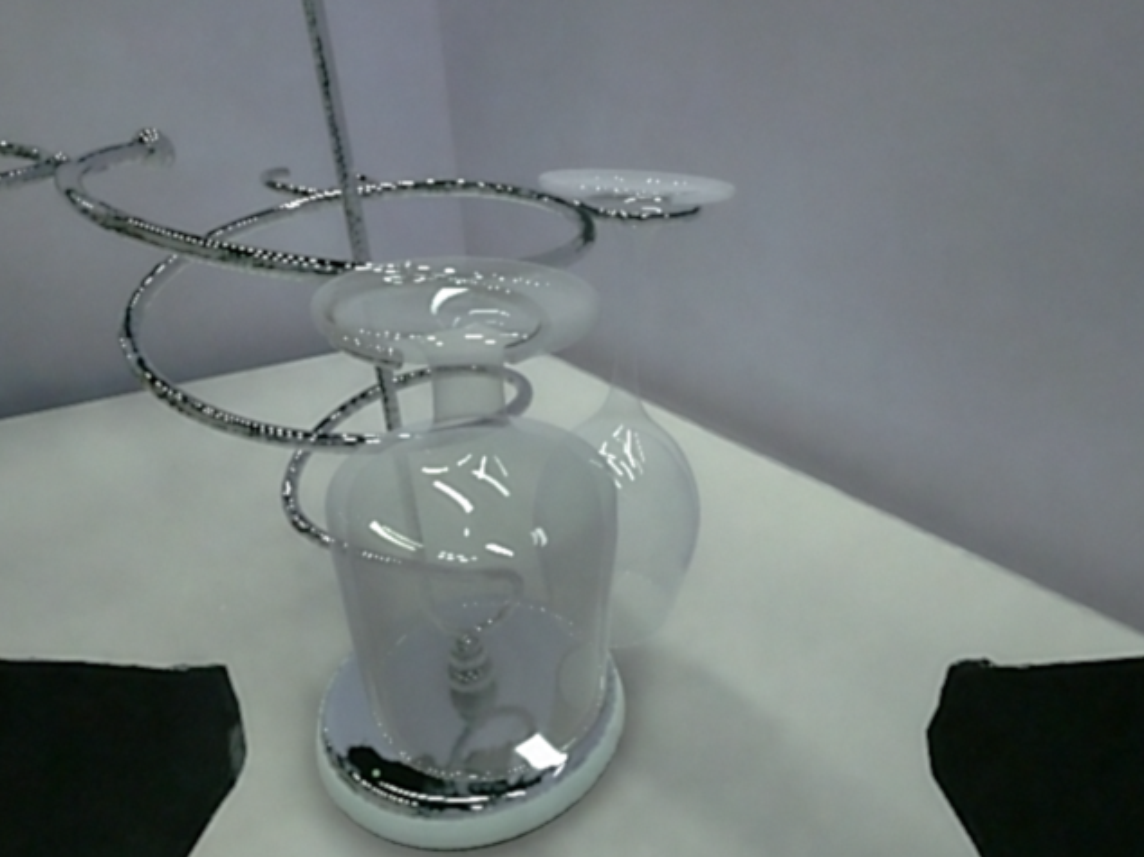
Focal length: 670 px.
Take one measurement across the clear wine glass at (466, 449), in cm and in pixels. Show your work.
Real size: about 12.5 cm
Edges: (453, 256), (491, 781)
Size in the image = sqrt((491 - 453)^2 + (781 - 256)^2) = 526 px
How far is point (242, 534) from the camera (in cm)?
47.6
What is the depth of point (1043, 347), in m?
0.396
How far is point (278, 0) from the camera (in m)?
0.686
